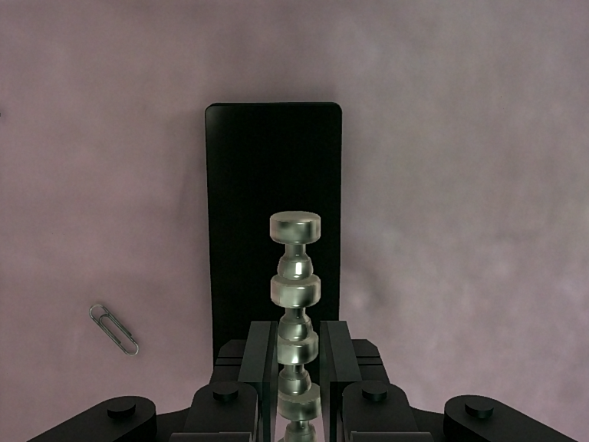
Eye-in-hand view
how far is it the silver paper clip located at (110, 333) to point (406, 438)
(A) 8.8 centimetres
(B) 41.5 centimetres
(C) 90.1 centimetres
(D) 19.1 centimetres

D

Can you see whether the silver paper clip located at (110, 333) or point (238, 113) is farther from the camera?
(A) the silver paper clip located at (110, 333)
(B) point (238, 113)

A

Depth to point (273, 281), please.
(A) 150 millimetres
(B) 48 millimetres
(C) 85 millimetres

A

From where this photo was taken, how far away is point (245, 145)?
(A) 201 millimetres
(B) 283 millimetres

A

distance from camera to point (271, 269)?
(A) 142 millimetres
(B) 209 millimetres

B

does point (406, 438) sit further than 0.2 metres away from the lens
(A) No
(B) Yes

A

